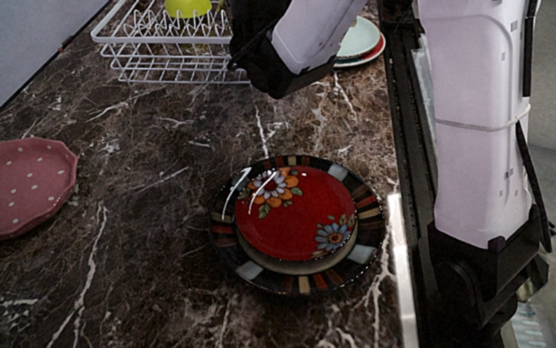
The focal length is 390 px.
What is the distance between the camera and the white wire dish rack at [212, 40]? 0.646 m
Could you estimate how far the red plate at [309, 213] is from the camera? 0.516 m
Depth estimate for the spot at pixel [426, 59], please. 0.807 m
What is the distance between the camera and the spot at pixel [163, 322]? 0.433 m
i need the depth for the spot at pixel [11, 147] 0.608 m
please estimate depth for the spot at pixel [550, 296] 0.443 m
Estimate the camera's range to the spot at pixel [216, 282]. 0.466 m
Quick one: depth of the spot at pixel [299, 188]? 0.547 m
